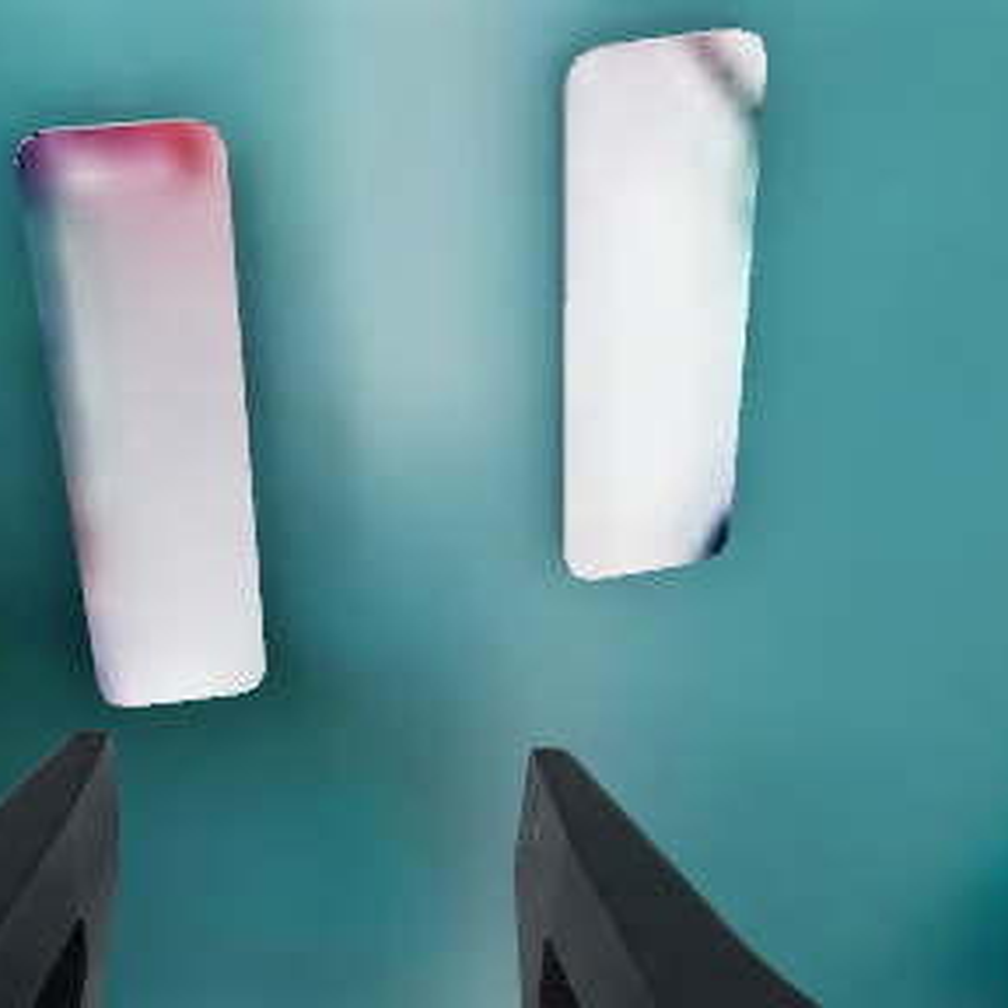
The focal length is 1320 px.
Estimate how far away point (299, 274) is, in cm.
13.1
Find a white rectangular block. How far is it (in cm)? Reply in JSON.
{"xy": [687, 99], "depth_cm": 12.5}
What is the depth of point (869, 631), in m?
0.167
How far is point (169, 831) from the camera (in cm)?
16.7
